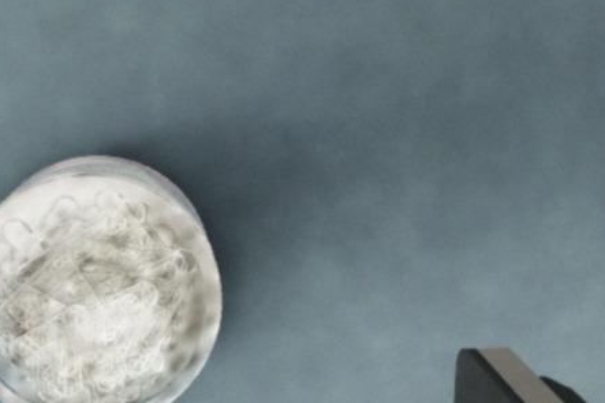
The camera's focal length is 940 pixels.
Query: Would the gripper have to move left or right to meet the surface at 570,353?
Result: right
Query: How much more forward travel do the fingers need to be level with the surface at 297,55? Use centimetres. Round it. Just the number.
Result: 10
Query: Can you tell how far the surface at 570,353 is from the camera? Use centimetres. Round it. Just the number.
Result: 26
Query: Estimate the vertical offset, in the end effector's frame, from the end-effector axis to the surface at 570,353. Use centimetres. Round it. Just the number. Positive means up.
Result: -3
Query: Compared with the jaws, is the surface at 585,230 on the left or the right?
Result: right
